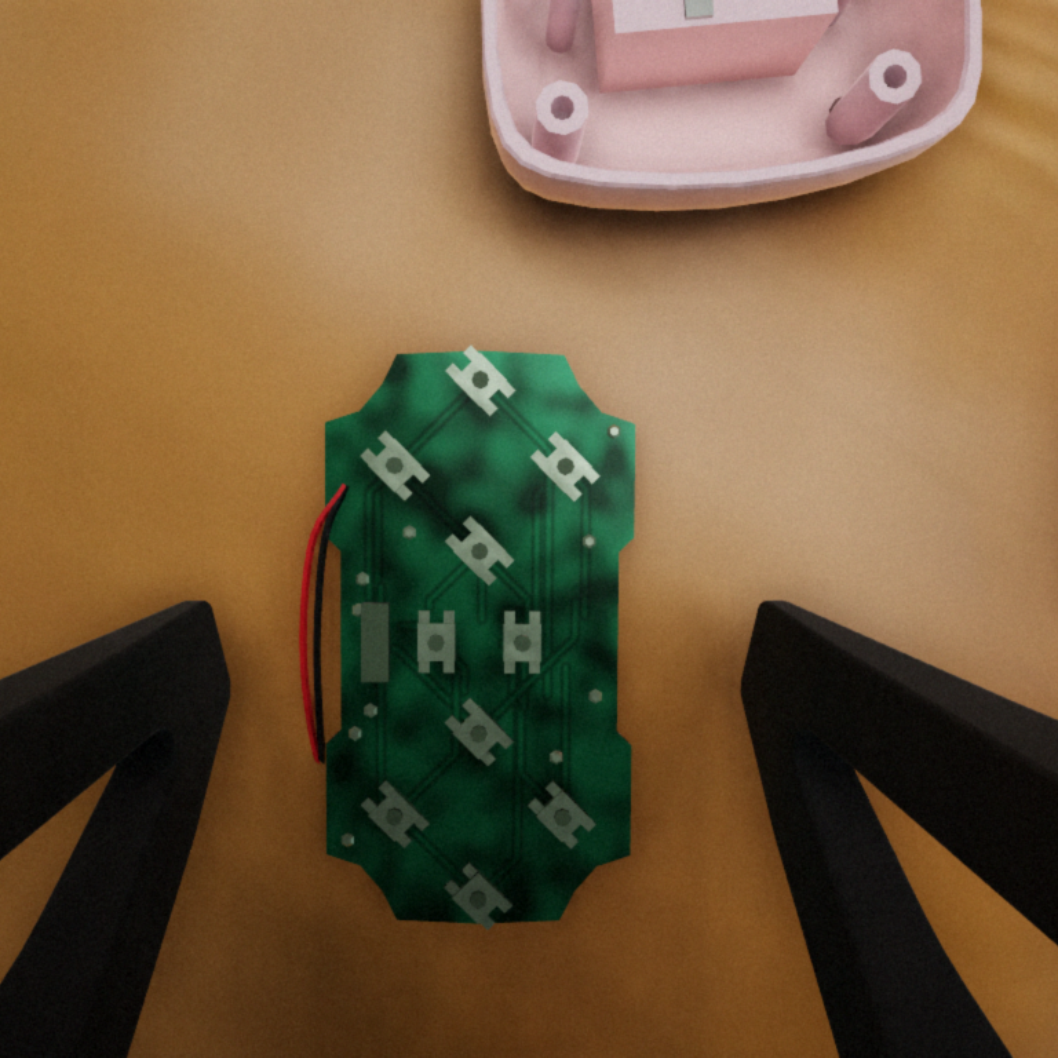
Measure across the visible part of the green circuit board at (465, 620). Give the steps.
Actual size ≈ 7.4 cm
Opposite edges: (462, 922), (469, 345)
Size in the image = √((469 − 462)² + (922 − 345)²) = 577 px
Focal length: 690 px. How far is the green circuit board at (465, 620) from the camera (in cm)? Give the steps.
Depth = focal length × actual size / size in the image = 690 × 7.4 / 577 = 8.8 cm
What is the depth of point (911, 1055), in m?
0.056
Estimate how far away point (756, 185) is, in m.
0.075
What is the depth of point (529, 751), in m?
0.090
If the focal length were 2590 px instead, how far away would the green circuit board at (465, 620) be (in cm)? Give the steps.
Depth = focal length × actual size / size in the image = 2590 × 7.4 / 577 = 33.2 cm
